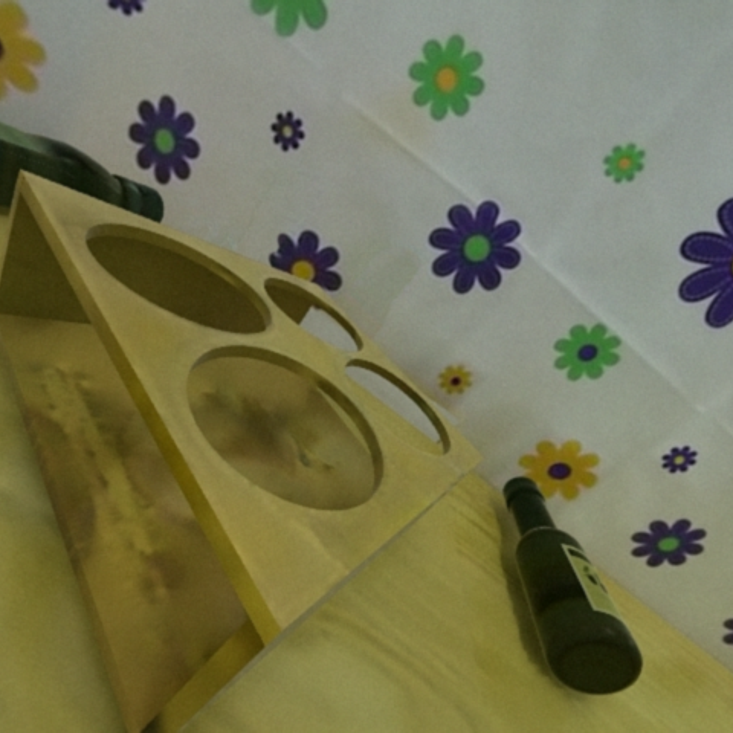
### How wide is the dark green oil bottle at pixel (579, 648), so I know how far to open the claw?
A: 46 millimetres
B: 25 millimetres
A: 46 millimetres

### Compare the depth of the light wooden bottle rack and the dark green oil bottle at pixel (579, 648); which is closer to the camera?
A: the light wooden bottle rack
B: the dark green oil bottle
A: the light wooden bottle rack

